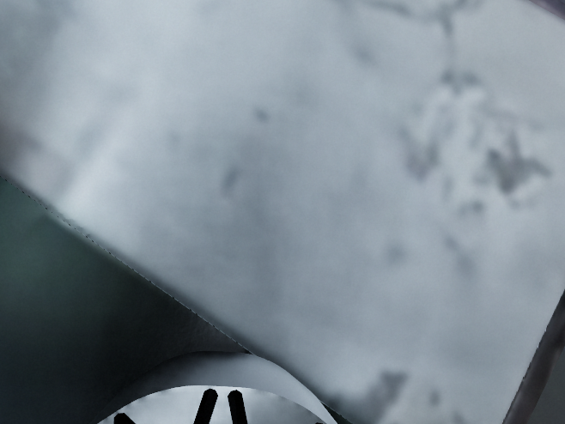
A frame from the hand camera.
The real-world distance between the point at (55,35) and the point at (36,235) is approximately 61 mm.
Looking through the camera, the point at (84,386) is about 110 mm away.
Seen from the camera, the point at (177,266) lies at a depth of 122 mm.
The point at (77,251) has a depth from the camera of 116 mm.
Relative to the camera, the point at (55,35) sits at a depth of 128 mm.
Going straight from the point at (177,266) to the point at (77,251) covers 29 mm.
